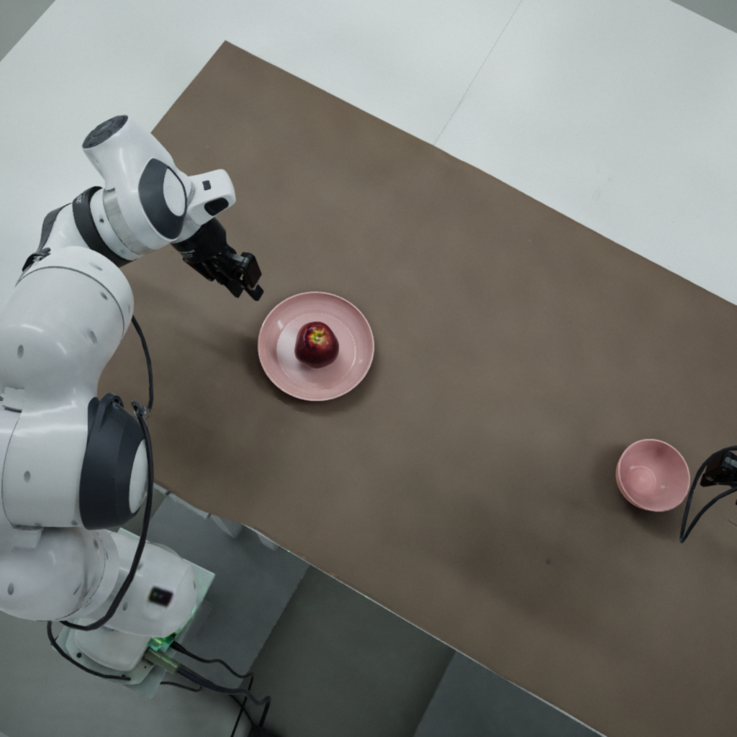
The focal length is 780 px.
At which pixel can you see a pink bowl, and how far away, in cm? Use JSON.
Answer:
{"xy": [640, 476], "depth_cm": 131.7}

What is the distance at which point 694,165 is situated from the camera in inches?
60.36

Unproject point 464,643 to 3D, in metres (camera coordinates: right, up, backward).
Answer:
(0.150, -0.429, -1.216)

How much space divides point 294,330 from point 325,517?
324 millimetres

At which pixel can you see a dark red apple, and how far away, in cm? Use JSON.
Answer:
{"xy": [318, 336], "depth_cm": 126.6}

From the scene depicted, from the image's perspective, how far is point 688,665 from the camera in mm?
1233

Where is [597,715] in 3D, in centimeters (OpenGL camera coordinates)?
(35.3, -53.5, -119.8)

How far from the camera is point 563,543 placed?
50.29 inches

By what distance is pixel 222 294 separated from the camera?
4.492ft

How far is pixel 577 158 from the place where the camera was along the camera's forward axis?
1.51m

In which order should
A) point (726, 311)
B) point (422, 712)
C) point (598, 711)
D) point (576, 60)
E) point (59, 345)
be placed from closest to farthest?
point (59, 345) < point (598, 711) < point (726, 311) < point (576, 60) < point (422, 712)

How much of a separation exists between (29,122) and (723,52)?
4.598 ft

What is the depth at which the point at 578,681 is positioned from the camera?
1.21 metres

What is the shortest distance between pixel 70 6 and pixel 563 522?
1360 mm

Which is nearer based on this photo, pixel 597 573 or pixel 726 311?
pixel 597 573

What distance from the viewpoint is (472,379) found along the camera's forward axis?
1354 millimetres

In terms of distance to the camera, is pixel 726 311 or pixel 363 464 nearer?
pixel 363 464

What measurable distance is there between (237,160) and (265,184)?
74 millimetres

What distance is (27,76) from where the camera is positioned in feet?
4.88
